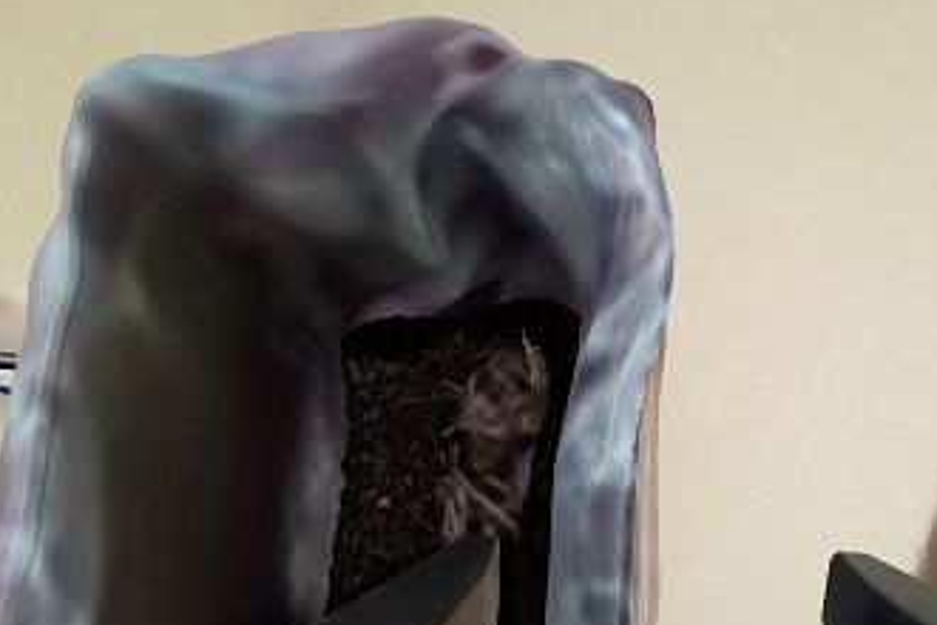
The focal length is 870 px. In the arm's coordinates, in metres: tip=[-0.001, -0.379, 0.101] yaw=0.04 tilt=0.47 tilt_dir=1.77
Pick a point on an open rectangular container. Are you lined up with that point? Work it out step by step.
Open rectangular container: pixel (114, 558)
Going straight down, the gripper lands at: (655, 566)
Offset right in the image ≈ -0.091 m
Offset up in the image ≈ -0.001 m
Image right, in the arm's axes = (cos(yaw), sin(yaw)) = (cos(0.04), sin(0.04)) = (0.999, 0.040)
Image up, in the arm's axes = (-sin(yaw), cos(yaw)) = (-0.040, 0.999)
Move = offset right * image right + offset up * image up = -0.091 * (0.999, 0.040) + (-0.001) * (-0.040, 0.999) = (-0.091, -0.005) m
New position = tip + move = (-0.001, -0.379) + (-0.091, -0.005) = (-0.092, -0.384) m
Distance to move = sqrt((-0.091)^2 + (-0.005)^2) = 0.091 m
Lined up (within 0.02 m)? 0.091 >= 0.02, so no
